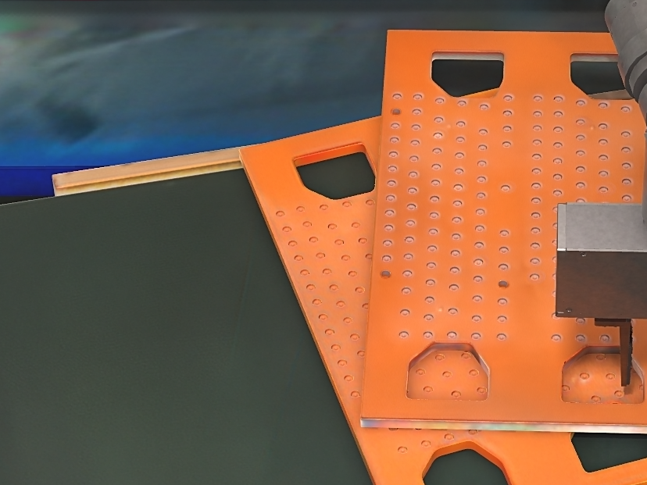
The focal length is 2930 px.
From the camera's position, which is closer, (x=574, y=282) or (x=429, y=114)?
(x=574, y=282)

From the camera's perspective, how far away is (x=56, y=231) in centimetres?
242.1

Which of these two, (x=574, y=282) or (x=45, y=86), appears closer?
(x=574, y=282)

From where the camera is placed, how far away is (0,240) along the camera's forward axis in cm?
241.7

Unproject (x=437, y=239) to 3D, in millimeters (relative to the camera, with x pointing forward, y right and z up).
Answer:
(2369, 92, 3)

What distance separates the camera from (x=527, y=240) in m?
2.36

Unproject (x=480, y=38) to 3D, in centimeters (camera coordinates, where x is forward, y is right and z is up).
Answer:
(253.6, 13.6, 17.7)

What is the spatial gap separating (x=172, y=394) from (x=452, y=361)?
221 mm

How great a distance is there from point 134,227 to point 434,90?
0.29 meters

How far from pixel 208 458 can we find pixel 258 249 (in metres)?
0.22

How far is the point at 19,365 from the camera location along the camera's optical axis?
232.0cm

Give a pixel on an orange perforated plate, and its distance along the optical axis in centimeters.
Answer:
[334,299], 234.2 centimeters

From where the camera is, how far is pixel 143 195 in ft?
8.03

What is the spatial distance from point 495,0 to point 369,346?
43.7 centimetres

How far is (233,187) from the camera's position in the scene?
245.0cm

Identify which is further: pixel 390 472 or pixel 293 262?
pixel 293 262

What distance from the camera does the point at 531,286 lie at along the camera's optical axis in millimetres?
2329

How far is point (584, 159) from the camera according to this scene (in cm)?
242.7
